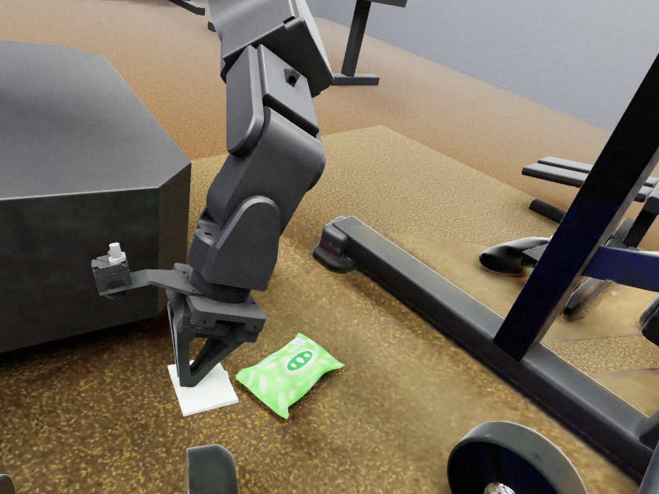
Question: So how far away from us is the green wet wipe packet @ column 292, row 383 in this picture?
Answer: It's 0.637 m away.

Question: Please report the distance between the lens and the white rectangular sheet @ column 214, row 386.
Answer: Somewhere near 0.450 m.

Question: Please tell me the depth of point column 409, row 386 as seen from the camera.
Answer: Roughly 0.717 m from the viewpoint.

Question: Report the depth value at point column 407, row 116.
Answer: Depth: 2.029 m.

